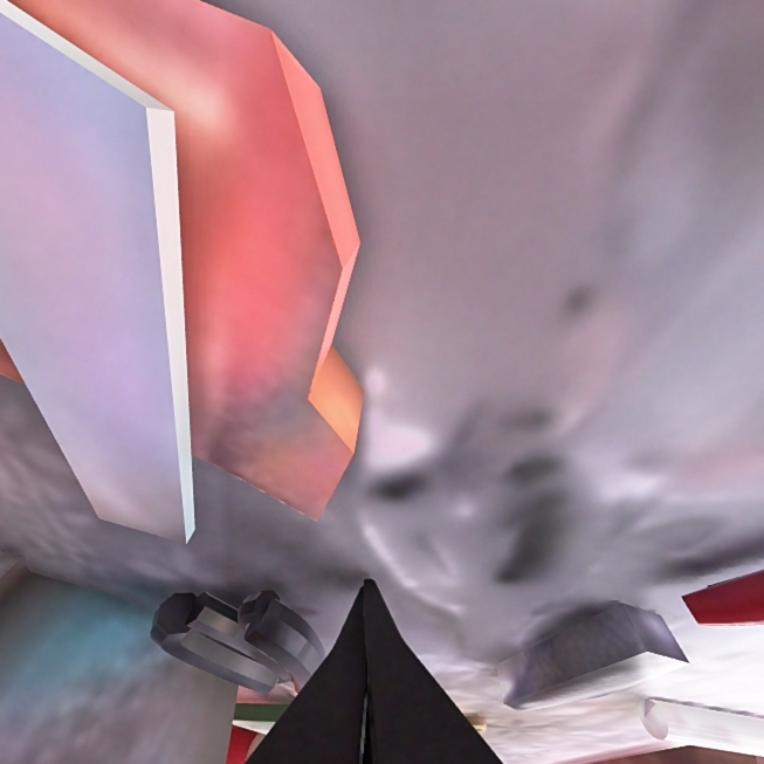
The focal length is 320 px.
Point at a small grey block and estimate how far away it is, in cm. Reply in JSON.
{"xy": [598, 651], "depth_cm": 10.0}
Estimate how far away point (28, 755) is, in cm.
8.6
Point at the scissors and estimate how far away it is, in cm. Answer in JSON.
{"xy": [287, 642], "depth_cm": 9.4}
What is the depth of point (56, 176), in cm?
2.3
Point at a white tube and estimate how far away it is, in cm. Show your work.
Location: (702, 729)
Opposite edges: (725, 749), (731, 713)
Size in pixels = sqrt((731 - 725)^2 + (749 - 713)^2) = 36 px
Physical size ≈ 1.7 cm
Distance from the camera = focal length * physical size / size in pixels = 320 * 1.7 / 36 = 15.1 cm
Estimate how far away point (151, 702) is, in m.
0.11
